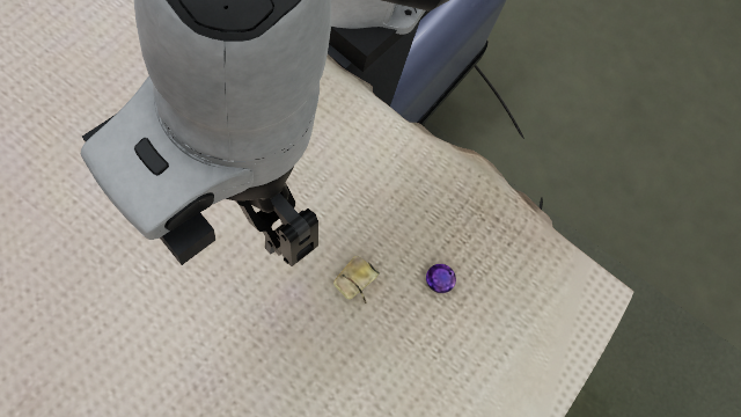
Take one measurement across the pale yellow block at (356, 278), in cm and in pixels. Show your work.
Physical size ≈ 3.9 cm
Edge pixels: (347, 298), (365, 261)
Apparent size = √((365 - 347)² + (298 - 261)²) = 41 px
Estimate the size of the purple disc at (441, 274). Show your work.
Physical size ≈ 2.7 cm
Edge pixels: (441, 264), (441, 293)
Apparent size = 293 - 264 = 29 px
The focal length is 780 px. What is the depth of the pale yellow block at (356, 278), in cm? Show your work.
Depth = focal length × physical size / apparent size = 780 × 3.9 / 41 = 74.2 cm
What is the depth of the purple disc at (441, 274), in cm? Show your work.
Depth = focal length × physical size / apparent size = 780 × 2.7 / 29 = 72.6 cm
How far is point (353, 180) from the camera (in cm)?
74.5
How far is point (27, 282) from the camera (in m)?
0.66
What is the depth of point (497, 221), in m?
0.75
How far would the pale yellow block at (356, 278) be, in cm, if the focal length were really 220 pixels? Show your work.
Depth = focal length × physical size / apparent size = 220 × 3.9 / 41 = 20.9 cm
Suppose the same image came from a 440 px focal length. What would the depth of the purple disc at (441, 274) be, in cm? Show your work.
Depth = focal length × physical size / apparent size = 440 × 2.7 / 29 = 41.0 cm
